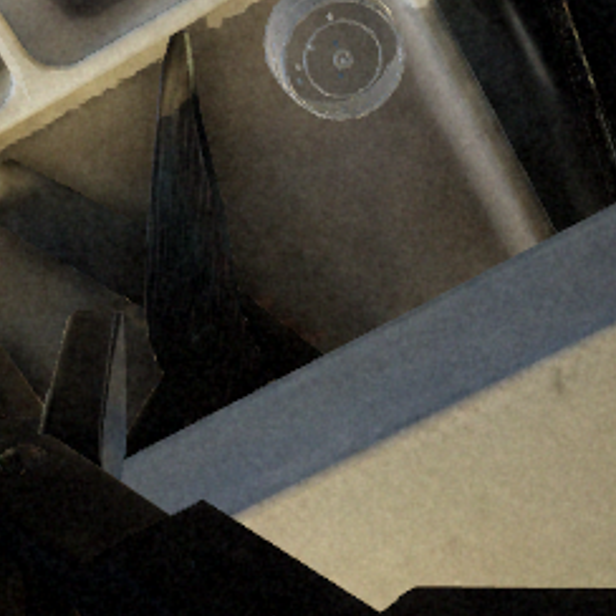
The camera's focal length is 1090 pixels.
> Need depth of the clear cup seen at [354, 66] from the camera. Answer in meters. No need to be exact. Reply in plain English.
0.28 meters from the camera.
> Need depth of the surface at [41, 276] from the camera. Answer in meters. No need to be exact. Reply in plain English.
0.32 meters from the camera.
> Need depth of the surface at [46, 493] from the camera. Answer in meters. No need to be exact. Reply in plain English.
0.10 meters from the camera.
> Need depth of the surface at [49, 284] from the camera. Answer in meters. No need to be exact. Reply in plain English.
0.32 meters from the camera.
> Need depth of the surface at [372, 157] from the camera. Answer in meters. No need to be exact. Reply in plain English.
0.32 meters from the camera.
